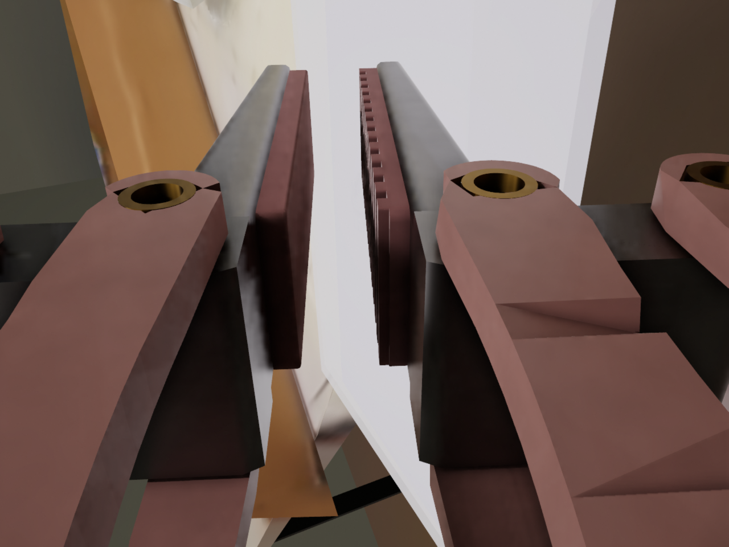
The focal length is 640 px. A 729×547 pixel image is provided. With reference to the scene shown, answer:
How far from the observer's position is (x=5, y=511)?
25 mm

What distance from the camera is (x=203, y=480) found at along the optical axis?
60 millimetres

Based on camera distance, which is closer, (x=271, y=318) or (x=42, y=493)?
(x=42, y=493)

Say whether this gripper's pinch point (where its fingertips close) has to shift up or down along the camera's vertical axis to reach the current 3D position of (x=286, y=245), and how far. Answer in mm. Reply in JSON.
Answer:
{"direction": "down", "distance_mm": 23}

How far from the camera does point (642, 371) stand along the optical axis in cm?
3.1

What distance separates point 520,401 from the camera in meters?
0.032

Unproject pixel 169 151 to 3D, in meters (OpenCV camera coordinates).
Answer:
(-0.125, -0.078, 0.410)

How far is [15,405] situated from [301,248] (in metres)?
0.050

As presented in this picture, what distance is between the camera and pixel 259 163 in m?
0.070

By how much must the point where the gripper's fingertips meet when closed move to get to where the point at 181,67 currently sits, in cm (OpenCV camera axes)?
(-11.8, -11.3, 32.0)

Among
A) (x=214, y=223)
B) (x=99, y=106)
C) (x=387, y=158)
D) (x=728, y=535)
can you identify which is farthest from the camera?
(x=99, y=106)

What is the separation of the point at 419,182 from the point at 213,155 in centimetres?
2.4

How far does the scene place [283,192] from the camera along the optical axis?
6.5 centimetres

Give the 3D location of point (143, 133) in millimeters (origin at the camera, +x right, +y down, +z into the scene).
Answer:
(-142, -90, 411)

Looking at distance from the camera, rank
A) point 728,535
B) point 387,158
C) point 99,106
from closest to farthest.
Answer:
1. point 728,535
2. point 387,158
3. point 99,106

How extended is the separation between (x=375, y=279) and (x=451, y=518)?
0.029 meters

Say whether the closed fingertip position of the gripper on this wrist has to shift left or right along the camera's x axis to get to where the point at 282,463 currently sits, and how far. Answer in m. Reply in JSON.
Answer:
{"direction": "left", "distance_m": 0.041}

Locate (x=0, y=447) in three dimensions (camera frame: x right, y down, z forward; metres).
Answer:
(-0.016, 0.008, 0.028)

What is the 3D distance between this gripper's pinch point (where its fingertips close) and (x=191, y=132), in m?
0.330

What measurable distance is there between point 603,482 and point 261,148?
0.189 feet

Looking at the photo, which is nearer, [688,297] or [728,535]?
[728,535]

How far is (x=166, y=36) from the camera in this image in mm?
438

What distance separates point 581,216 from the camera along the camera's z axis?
45mm

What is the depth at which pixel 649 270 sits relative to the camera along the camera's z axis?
0.163 feet

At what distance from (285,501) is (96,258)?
0.334 m

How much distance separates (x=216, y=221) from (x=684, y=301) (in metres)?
0.038

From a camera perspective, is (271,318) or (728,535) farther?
(271,318)
